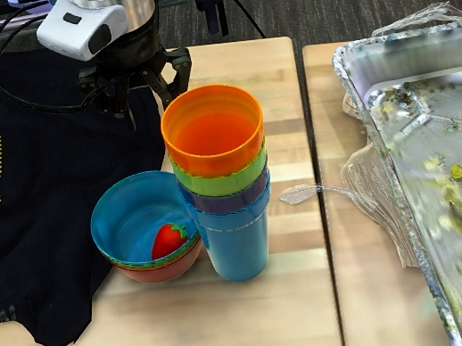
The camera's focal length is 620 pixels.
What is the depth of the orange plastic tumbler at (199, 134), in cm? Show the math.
Real span ≈ 8.9 cm
Edge pixels: (166, 146), (262, 114)
Span in the image = √((262 - 166)² + (146 - 114)²) = 101 px
Distance from the camera = focal length × real span / span in the image = 620 × 8.9 / 101 = 54.6 cm
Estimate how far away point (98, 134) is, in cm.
84.1
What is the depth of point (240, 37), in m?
2.54
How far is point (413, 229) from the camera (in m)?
0.64
